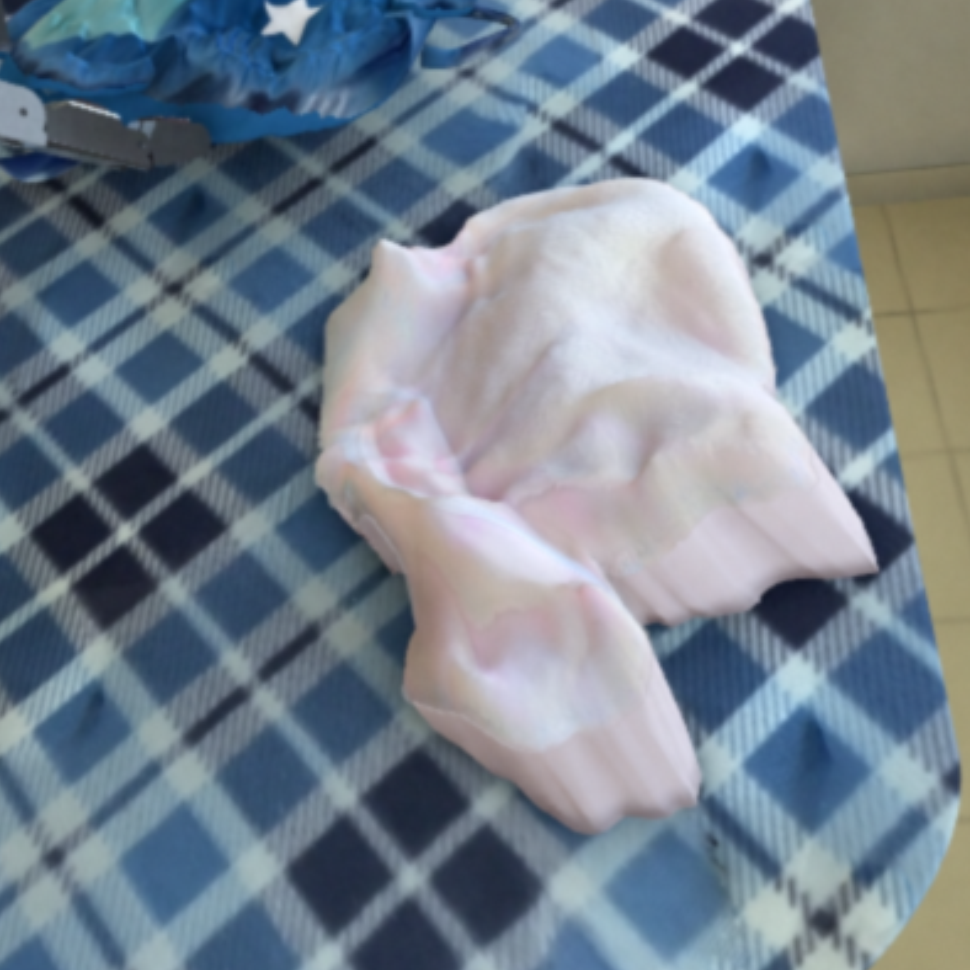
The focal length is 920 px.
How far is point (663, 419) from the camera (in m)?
0.519
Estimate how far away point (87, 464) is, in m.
0.643
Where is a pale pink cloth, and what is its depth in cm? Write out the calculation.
Pixel: (643, 459)
Edge pixels: (406, 582), (787, 409)
Span in pixels = √((787 − 406)² + (582 − 409)²) = 418 px
True span ≈ 23.6 cm
Depth = focal length × true span ÷ span in pixels = 920 × 23.6 ÷ 418 = 51.9 cm
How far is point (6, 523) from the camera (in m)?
0.632
